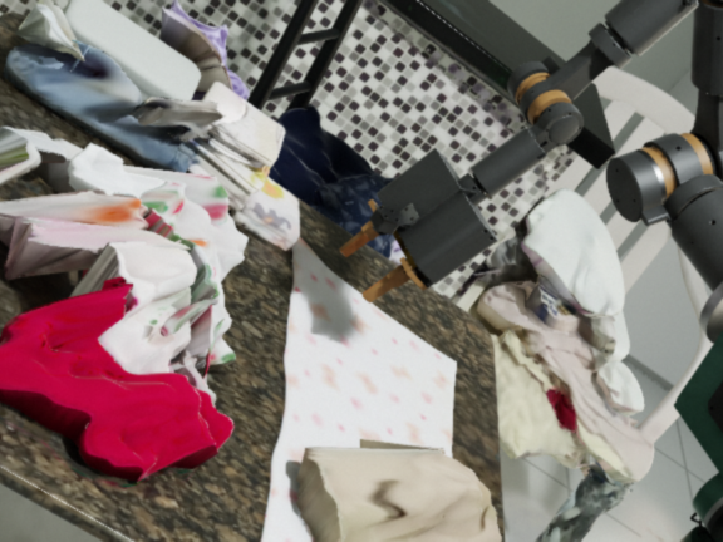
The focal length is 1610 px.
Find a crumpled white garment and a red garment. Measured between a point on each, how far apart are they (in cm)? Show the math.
Crumpled white garment: pixel (11, 163), depth ~ 161.5 cm
Red garment: pixel (149, 434), depth ~ 147.1 cm
Gap in the image plane ~ 30.5 cm
Depth gap = 161.5 - 147.1 = 14.4 cm
Distance = sqrt(gap in the image plane**2 + depth gap**2) = sqrt(30.5**2 + 14.4**2) = 33.7 cm
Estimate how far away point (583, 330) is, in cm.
301.5
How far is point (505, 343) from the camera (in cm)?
295.1
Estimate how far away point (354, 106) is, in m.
2.714
